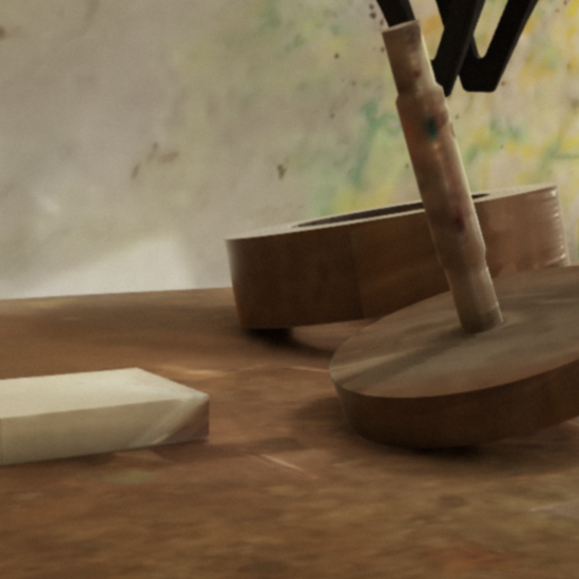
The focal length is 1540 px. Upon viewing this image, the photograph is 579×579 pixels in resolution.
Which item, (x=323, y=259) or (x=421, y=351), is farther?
(x=323, y=259)

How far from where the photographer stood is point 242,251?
0.592 meters

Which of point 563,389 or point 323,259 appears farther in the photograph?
point 323,259

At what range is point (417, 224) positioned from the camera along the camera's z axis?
55.4cm

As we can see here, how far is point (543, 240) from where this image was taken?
1.903 ft

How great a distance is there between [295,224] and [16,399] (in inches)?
8.93

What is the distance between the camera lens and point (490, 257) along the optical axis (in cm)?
56.2

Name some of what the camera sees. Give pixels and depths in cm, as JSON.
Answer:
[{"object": "white rectangular block", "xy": [7, 417], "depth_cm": 42.5}]

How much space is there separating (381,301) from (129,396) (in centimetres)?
13.8

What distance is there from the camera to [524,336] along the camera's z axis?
458 millimetres

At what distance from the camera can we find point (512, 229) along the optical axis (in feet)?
1.862

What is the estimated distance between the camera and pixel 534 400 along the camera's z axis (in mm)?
427

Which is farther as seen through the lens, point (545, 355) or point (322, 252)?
point (322, 252)

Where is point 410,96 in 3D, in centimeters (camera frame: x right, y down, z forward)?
(3.6, -5.7, 45.3)

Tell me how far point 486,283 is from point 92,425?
127 millimetres

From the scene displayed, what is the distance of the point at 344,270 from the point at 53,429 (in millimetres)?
161

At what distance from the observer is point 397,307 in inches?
21.93

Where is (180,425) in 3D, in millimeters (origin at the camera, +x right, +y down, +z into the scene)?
(-31, 39, 448)
